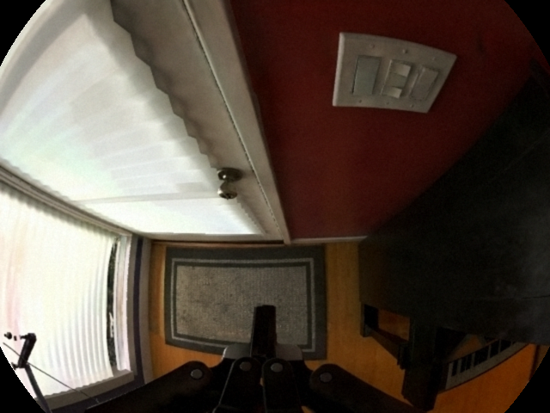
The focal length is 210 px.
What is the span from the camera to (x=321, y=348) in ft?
3.539

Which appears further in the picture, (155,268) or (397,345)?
(155,268)

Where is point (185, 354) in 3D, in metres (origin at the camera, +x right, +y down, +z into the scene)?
(-0.625, 1.032, 1.137)

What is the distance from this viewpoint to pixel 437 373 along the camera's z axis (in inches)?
13.43

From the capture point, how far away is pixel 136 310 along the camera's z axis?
115.6 cm

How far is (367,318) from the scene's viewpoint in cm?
100.4

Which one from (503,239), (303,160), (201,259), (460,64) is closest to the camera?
(460,64)

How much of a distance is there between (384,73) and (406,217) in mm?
525

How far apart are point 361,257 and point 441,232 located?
774mm

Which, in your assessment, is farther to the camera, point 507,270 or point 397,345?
point 397,345

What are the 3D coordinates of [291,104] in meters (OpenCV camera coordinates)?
(0.025, -0.155, 0.297)

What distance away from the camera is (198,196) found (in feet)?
2.000

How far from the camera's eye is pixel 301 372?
0.066 meters

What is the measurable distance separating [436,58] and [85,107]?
0.542 meters

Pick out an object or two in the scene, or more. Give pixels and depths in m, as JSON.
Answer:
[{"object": "rocker switch", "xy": [368, 68], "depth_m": 0.211}, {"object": "switch plate", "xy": [345, 76], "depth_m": 0.231}]

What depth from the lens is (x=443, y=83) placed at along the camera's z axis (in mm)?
204

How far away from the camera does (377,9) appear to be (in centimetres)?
13.9

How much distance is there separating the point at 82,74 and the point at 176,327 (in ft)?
4.968
